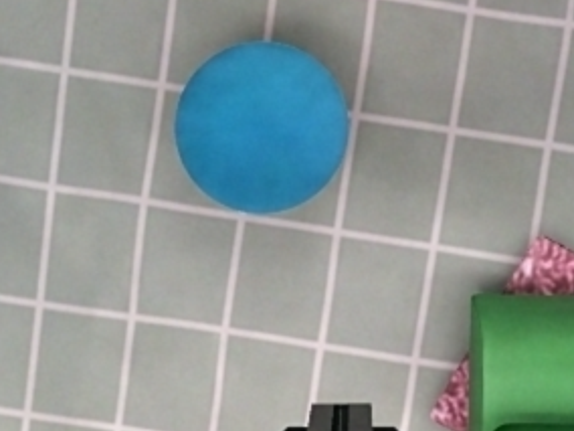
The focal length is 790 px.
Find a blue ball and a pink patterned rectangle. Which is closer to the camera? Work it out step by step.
Blue ball: pixel (241, 118), depth ≈ 24.8 cm
Pink patterned rectangle: pixel (546, 270), depth ≈ 30.7 cm
Comparison: 24.8 < 30.7
Answer: blue ball
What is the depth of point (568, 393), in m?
0.27
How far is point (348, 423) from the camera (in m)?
0.17
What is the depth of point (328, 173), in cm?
26.7
